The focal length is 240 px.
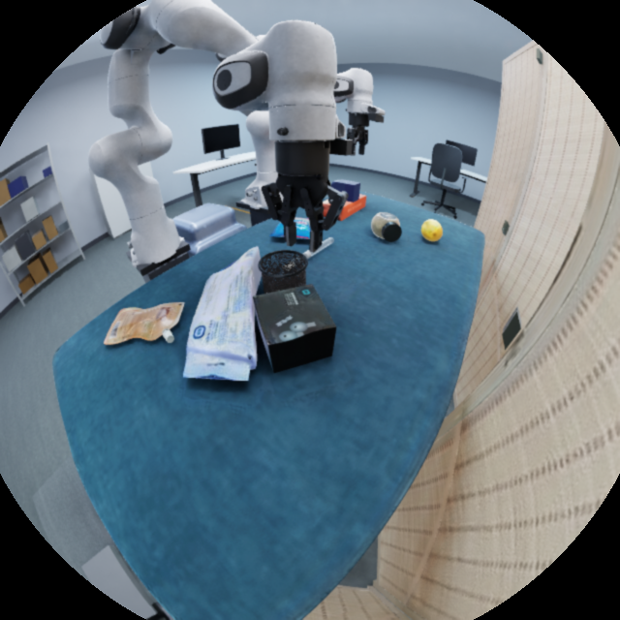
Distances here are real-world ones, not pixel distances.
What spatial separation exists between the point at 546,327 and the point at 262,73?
455 millimetres

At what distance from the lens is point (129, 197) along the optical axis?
0.45m

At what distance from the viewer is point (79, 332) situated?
0.40 m

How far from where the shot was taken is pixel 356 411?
12.19 inches

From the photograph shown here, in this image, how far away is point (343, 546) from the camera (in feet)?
0.57

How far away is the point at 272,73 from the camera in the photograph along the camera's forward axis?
18.5 centimetres

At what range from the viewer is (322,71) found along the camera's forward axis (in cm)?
17.9

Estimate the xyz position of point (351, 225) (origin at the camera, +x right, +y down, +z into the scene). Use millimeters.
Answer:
(138, -285, 769)

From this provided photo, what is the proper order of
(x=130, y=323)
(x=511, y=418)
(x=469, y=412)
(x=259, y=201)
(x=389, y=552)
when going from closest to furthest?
(x=511, y=418) < (x=469, y=412) < (x=130, y=323) < (x=389, y=552) < (x=259, y=201)

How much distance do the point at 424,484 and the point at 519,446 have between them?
0.32 meters

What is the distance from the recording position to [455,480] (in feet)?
1.03

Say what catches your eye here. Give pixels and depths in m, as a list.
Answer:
- orange pouch [127,321]: 0.400 m
- black box [282,320]: 0.342 m
- black mesh holder [271,289]: 0.426 m

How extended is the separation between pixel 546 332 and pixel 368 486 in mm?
286

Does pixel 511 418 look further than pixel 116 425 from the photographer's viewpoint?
No

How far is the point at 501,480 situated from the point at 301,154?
0.52 m

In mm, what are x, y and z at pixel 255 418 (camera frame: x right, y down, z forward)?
(-74, 148, 300)

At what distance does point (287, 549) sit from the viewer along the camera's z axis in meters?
0.17

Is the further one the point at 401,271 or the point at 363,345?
the point at 401,271
